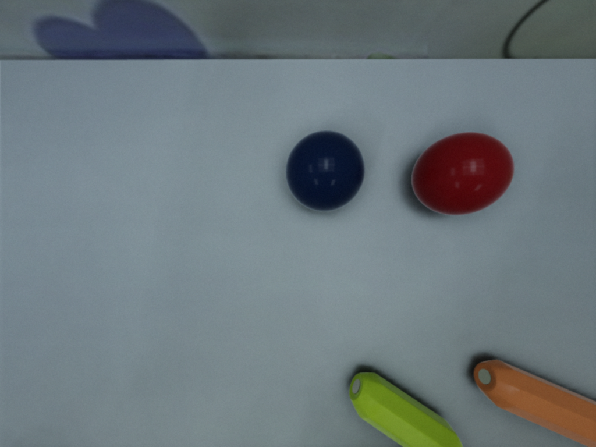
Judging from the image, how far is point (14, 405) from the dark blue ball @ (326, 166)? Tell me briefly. Straight-line distance, point (14, 405) to the dark blue ball @ (326, 166): 20.2 centimetres.
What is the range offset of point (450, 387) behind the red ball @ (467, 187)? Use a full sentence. Seen from the camera, point (450, 387) lies further off than the red ball @ (467, 187) by about 2.7 centimetres.
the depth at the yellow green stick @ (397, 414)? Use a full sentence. The camera depth at the yellow green stick @ (397, 414) is 8.6 centimetres.
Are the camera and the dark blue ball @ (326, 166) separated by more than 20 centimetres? no
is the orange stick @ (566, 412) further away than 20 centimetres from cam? no
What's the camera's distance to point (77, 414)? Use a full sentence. In camera coordinates, point (77, 414) has a depth of 10.8 centimetres.
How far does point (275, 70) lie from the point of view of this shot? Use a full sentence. Point (275, 70) is at a depth of 11.2 centimetres.
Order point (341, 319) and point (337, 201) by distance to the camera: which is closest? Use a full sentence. Comparing how far point (341, 319) and point (337, 201) are from the camera, the nearer is point (337, 201).
